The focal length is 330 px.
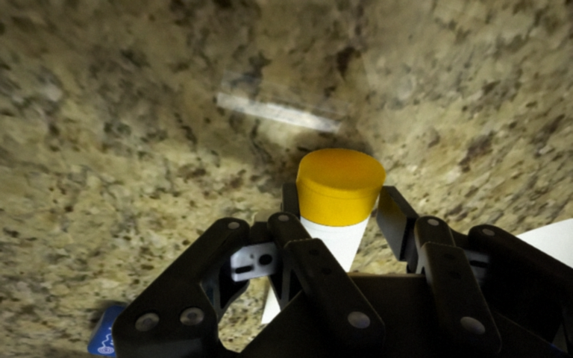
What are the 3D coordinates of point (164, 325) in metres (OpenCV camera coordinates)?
(-0.028, 0.033, 0.075)

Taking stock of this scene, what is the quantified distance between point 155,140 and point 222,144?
1.22 inches

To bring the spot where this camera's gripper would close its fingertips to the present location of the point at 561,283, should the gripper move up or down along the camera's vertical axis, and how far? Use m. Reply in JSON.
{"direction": "down", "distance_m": 0.020}

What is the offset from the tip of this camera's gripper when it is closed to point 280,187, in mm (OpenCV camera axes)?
(-30, -5, 9)

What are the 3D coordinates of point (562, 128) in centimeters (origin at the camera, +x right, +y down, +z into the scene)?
(16.1, -2.9, 19.1)

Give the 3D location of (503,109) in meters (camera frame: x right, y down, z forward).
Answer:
(0.116, -0.037, 0.176)

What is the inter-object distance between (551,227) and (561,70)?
406mm

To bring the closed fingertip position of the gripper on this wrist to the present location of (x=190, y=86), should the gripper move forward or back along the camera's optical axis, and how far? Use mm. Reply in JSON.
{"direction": "back", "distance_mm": 33}

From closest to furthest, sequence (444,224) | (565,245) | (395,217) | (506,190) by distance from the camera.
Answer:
1. (444,224)
2. (395,217)
3. (506,190)
4. (565,245)

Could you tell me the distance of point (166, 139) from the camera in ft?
0.506

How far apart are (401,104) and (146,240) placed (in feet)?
0.523

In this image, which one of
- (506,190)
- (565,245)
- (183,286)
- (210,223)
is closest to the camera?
(183,286)

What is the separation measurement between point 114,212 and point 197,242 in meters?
0.093

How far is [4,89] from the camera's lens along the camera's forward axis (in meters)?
0.130

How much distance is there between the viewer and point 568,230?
46.7cm

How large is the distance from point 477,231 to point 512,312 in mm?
28

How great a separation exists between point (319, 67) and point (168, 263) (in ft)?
0.486

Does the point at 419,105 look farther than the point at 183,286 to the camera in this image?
Yes

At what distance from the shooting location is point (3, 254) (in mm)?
180

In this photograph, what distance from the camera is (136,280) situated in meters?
0.210

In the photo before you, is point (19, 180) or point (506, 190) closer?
point (19, 180)

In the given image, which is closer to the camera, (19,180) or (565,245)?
(19,180)

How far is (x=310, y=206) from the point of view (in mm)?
159

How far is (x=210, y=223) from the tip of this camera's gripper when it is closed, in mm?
74

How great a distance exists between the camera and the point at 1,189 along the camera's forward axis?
156 mm

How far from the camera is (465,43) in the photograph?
15.0cm

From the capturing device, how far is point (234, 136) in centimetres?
15.9
